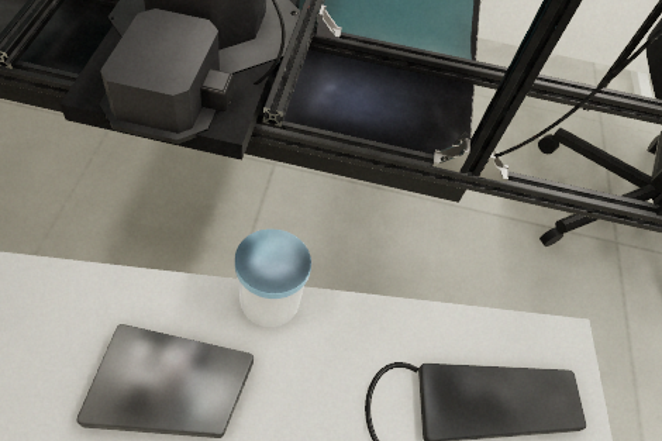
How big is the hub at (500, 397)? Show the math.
True size ≈ 13.9 cm
Edge pixels: (421, 404), (578, 391)
Size in pixels = √((578 - 421)² + (404 - 391)²) = 158 px
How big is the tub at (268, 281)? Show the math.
True size ≈ 8.6 cm
Edge pixels: (273, 230), (273, 326)
Size in pixels = 326 - 230 = 96 px
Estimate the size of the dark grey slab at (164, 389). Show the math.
True size ≈ 11.4 cm
Edge pixels: (96, 374), (236, 406)
Size in pixels = √((236 - 96)² + (406 - 374)²) = 144 px
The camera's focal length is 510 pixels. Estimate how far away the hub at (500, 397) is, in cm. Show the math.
Distance = focal length × true size / size in pixels = 510 × 13.9 / 158 = 44.9 cm
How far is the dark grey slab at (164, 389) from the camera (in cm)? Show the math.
Distance = focal length × true size / size in pixels = 510 × 11.4 / 144 = 40.4 cm
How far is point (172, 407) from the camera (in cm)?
39.9
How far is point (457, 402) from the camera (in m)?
0.424
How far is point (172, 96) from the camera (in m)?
0.452
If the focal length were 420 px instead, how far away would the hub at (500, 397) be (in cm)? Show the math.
Distance = focal length × true size / size in pixels = 420 × 13.9 / 158 = 36.9 cm
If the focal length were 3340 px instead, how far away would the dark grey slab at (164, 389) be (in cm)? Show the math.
Distance = focal length × true size / size in pixels = 3340 × 11.4 / 144 = 264.4 cm
